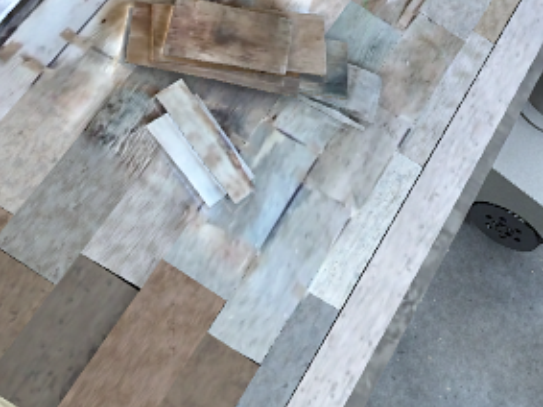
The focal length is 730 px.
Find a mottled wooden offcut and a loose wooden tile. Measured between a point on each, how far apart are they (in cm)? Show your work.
Mottled wooden offcut: at (183, 98), depth ≈ 104.0 cm
Loose wooden tile: at (300, 50), depth ≈ 108.8 cm
Offset across the image ≈ 18.3 cm
Depth offset = 108.8 − 104.0 = 4.8 cm
Total distance = √(offset across the image² + depth offset²) = √(18.3² + 4.8²) = 18.9 cm
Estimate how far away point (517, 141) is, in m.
1.655
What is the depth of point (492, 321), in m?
1.855
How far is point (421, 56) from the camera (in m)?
1.155
